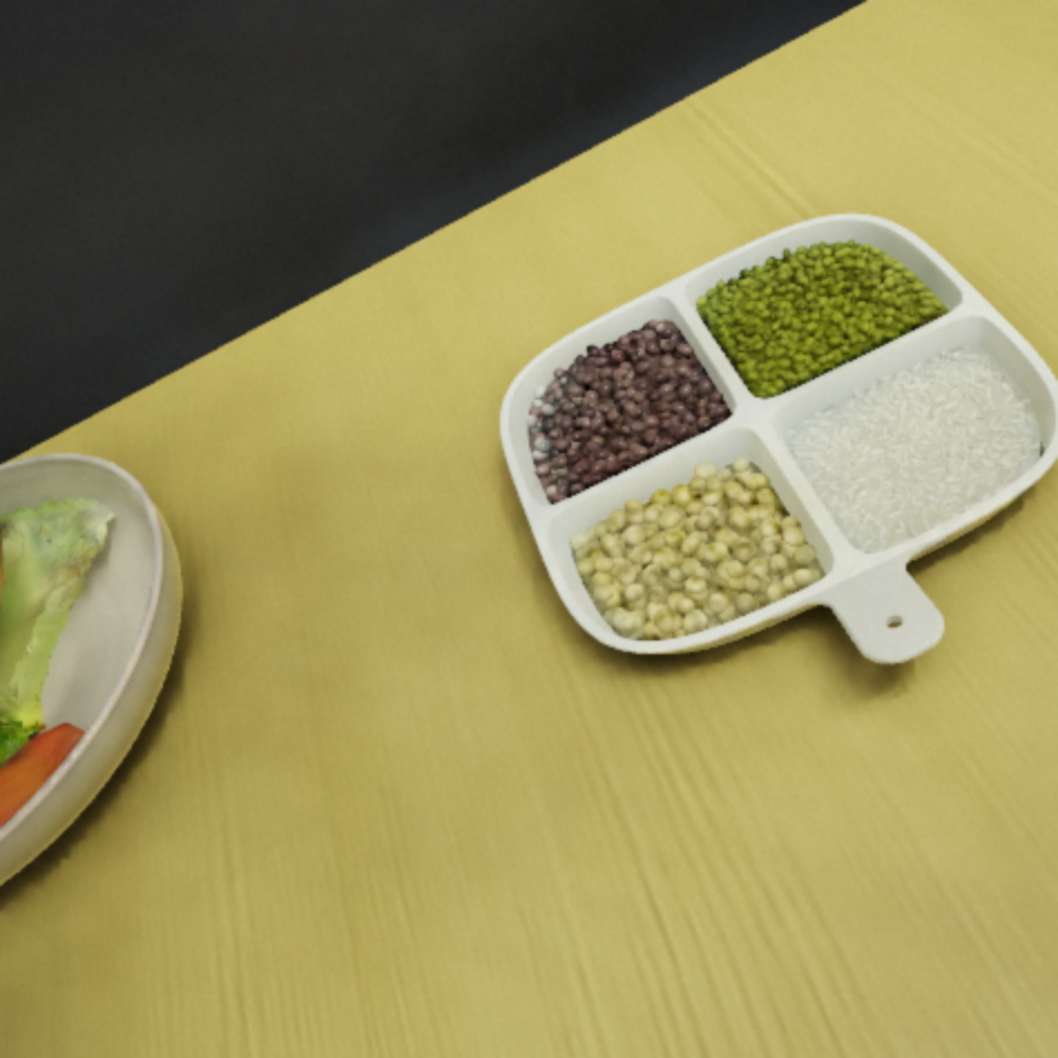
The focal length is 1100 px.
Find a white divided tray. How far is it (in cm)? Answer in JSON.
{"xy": [849, 581], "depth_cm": 30.7}
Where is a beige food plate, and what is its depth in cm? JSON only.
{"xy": [117, 695], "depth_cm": 36.5}
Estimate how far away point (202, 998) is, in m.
0.325
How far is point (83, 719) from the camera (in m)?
0.407
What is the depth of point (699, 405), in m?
0.375
